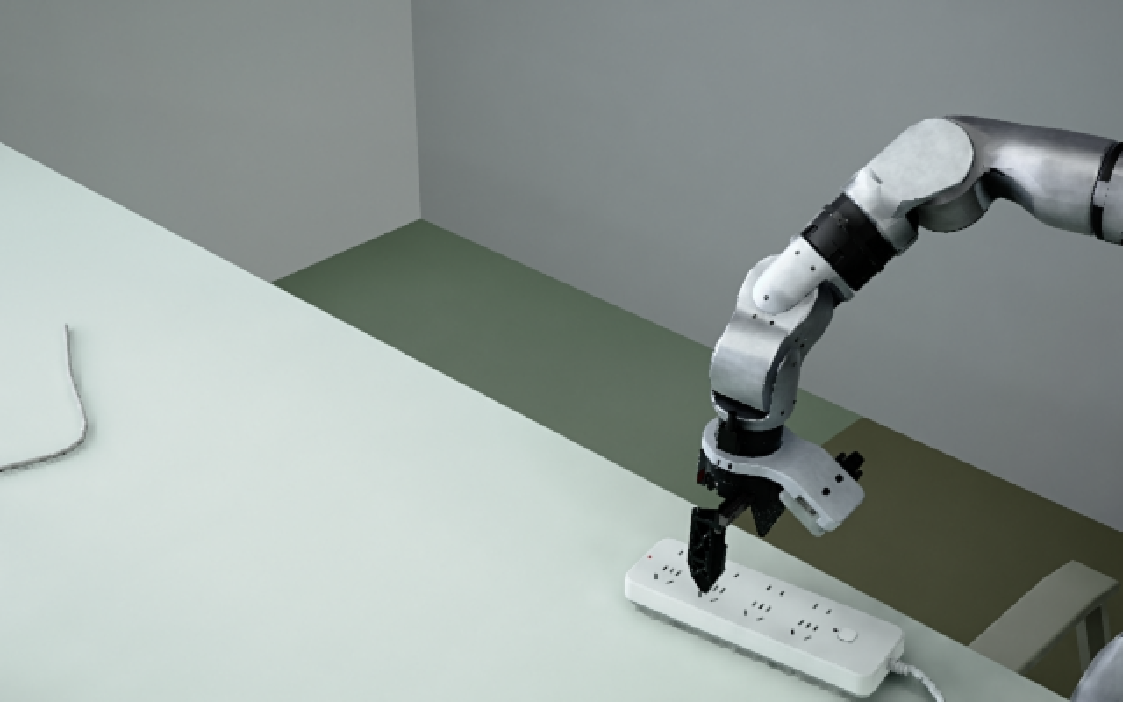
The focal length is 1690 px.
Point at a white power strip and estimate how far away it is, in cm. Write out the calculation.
Position in the image: (772, 608)
Edges: (633, 565), (908, 673)
Apparent size = √((908 - 633)² + (673 - 565)²) = 295 px
True size ≈ 22.7 cm
Distance = focal length × true size / apparent size = 1690 × 22.7 / 295 = 130.0 cm
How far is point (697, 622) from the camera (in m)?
1.29
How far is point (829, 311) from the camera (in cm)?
119.8
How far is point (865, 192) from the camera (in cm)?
116.8
